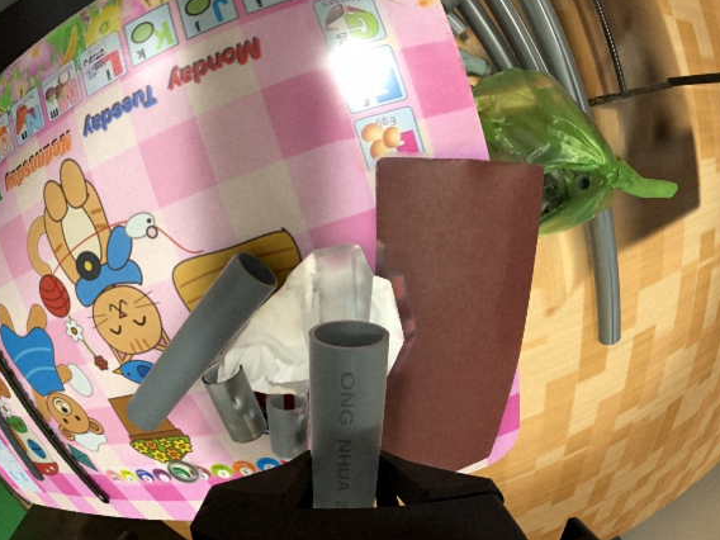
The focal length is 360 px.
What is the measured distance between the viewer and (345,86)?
164mm

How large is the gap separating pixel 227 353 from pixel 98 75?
0.184m

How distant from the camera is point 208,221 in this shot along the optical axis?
0.586 feet

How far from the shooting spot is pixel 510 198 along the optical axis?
187 millimetres

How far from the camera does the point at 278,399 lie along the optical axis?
0.706 feet

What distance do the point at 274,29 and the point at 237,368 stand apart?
0.191 meters

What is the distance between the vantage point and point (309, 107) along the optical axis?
166 mm

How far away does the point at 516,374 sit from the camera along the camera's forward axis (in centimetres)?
22.9

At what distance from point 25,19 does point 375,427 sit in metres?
0.486

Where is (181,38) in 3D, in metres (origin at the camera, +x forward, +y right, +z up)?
(0.146, -0.093, 0.123)

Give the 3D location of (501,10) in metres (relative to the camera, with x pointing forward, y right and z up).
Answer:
(0.382, 0.207, 0.357)

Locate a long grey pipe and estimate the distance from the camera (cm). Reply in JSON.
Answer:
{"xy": [548, 32], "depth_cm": 38.5}

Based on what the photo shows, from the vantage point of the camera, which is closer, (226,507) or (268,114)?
(226,507)

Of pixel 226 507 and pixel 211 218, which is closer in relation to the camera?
pixel 226 507

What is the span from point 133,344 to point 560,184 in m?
0.488

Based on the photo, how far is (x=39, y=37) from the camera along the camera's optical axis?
0.201 metres

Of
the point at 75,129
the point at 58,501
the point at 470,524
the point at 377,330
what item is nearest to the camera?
the point at 470,524

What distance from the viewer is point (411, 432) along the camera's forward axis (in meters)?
0.232
